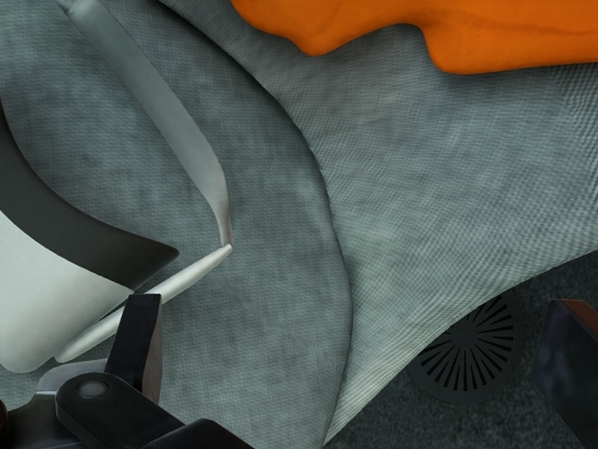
The lateral offset of the spot at (387, 160) from the gripper fingertips is 0.084 meters to the right.
To point right at the spot at (441, 94), I need to shift 0.103 meters to the right and 0.008 meters up.
Relative to the gripper, the spot at (541, 206) is on the right.
